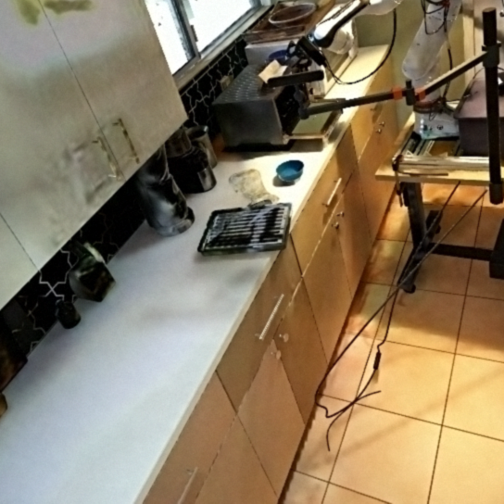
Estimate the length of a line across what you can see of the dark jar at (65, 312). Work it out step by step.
Actual span ~ 10.7 cm
Edge pixels: (57, 300), (75, 326)
Span in pixels = sqrt((75 - 57)**2 + (326 - 300)**2) = 32 px
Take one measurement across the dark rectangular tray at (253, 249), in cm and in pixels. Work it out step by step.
Actual span ~ 32.4 cm
Edge pixels: (203, 233), (289, 225)
Span in pixels = sqrt((289 - 203)**2 + (233 - 225)**2) = 86 px
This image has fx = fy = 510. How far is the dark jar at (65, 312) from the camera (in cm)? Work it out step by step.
Depth = focal length * actual span / span in pixels = 510 * 10.7 / 32 = 170.5 cm
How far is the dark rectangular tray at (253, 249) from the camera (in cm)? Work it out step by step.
Depth = focal length * actual span / span in pixels = 510 * 32.4 / 86 = 192.1 cm
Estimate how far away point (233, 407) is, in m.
1.554
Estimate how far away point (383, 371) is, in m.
2.296
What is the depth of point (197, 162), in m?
2.098
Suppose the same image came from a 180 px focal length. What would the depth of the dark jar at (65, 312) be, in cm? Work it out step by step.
Depth = focal length * actual span / span in pixels = 180 * 10.7 / 32 = 60.2 cm
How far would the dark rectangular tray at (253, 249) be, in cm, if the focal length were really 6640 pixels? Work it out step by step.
Depth = focal length * actual span / span in pixels = 6640 * 32.4 / 86 = 2501.6 cm
